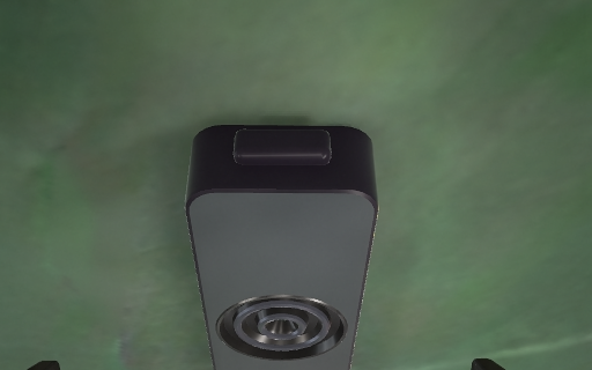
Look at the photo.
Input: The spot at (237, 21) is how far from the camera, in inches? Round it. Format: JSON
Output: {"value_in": 5}
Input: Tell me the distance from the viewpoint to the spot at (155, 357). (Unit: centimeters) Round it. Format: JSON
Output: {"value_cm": 25}
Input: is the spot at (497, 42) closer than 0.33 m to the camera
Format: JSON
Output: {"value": true}
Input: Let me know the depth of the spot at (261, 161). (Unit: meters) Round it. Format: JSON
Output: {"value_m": 0.14}
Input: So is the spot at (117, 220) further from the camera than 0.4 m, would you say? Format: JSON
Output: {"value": false}
